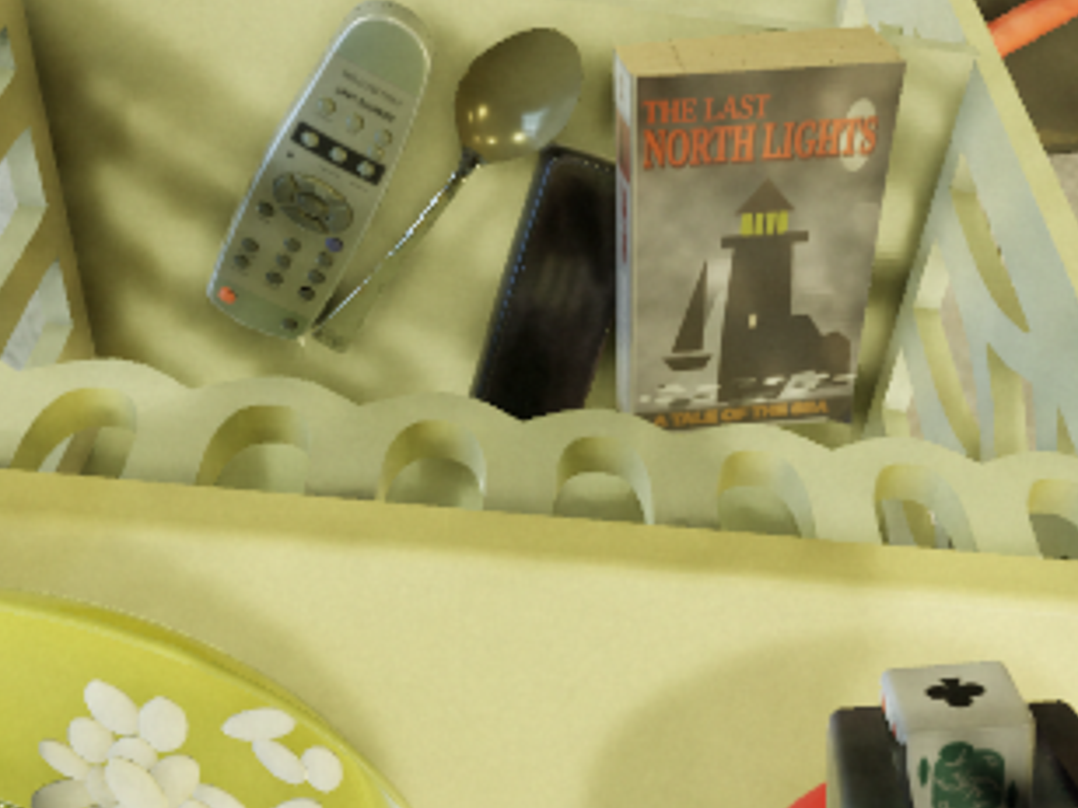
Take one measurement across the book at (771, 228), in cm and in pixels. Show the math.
Physical size ~ 10.9 cm
Edges: (616, 230), (878, 228)
Apparent size = sqrt((878 - 616)**2 + (230 - 228)**2) = 262 px
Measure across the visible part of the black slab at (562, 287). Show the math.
Physical size ~ 5.1 cm
Edges: (504, 270), (615, 303)
Apparent size = sqrt((615 - 504)**2 + (303 - 270)**2) = 116 px
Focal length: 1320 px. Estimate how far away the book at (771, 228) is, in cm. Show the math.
Distance from the camera = focal length * physical size / apparent size = 1320 * 10.9 / 262 = 54.9 cm
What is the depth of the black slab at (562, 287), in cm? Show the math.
Distance from the camera = focal length * physical size / apparent size = 1320 * 5.1 / 116 = 58.0 cm
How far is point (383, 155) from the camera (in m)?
0.527
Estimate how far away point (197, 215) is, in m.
0.571
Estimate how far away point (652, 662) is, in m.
0.277
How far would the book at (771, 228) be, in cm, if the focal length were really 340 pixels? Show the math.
Distance from the camera = focal length * physical size / apparent size = 340 * 10.9 / 262 = 14.1 cm
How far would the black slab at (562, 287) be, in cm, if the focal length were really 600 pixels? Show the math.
Distance from the camera = focal length * physical size / apparent size = 600 * 5.1 / 116 = 26.4 cm
